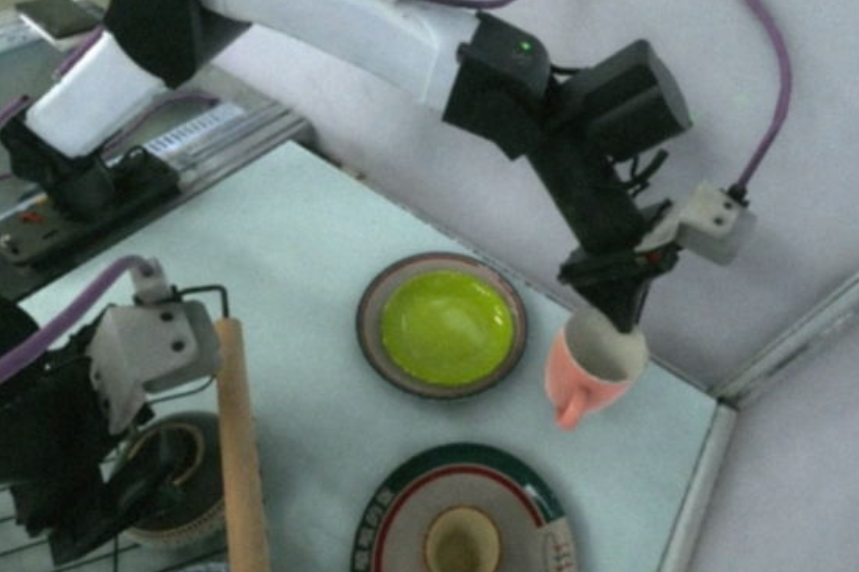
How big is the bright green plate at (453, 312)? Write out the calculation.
True size ≈ 14.9 cm
Edge pixels: (382, 328), (512, 328)
Size in pixels = 512 − 382 = 130 px
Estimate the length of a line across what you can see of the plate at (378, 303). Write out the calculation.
True size ≈ 19.9 cm
Edge pixels: (355, 326), (527, 326)
Size in pixels = 527 − 355 = 172 px
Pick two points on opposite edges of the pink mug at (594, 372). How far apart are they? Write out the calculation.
True size ≈ 7.9 cm
Edge pixels: (558, 336), (619, 397)
Size in pixels = √((619 − 558)² + (397 − 336)²) = 86 px
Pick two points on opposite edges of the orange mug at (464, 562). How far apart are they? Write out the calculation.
True size ≈ 6.2 cm
Edge pixels: (423, 560), (499, 564)
Size in pixels = √((499 − 423)² + (564 − 560)²) = 76 px
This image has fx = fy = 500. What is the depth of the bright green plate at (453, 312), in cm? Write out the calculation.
Depth = focal length × true size / size in pixels = 500 × 14.9 / 130 = 57.3 cm
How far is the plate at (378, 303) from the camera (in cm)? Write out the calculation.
Depth = focal length × true size / size in pixels = 500 × 19.9 / 172 = 57.8 cm
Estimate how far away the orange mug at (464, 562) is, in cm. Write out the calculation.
Depth = focal length × true size / size in pixels = 500 × 6.2 / 76 = 40.8 cm
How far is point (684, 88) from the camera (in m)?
0.438
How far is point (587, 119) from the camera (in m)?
0.365
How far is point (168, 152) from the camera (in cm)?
70.7
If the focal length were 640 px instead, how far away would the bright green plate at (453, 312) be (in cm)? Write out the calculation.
Depth = focal length × true size / size in pixels = 640 × 14.9 / 130 = 73.4 cm
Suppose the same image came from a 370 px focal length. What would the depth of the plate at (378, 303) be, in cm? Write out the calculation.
Depth = focal length × true size / size in pixels = 370 × 19.9 / 172 = 42.8 cm
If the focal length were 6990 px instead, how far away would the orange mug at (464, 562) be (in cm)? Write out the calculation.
Depth = focal length × true size / size in pixels = 6990 × 6.2 / 76 = 570.2 cm
